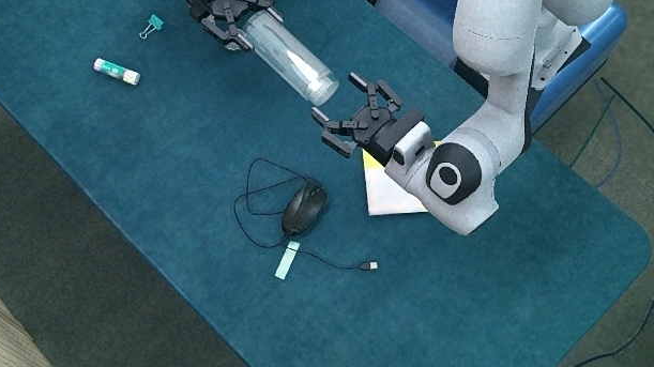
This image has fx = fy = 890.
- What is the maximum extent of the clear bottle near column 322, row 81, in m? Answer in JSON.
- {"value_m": 0.2}
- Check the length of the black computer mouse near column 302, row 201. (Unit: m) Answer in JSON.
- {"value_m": 0.1}
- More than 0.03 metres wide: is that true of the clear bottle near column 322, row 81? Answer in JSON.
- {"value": true}
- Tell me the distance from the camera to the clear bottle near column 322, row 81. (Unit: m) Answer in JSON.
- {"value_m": 1.5}
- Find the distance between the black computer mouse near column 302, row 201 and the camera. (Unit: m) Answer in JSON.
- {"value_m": 1.7}
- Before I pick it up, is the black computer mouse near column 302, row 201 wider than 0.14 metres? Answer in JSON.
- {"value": false}
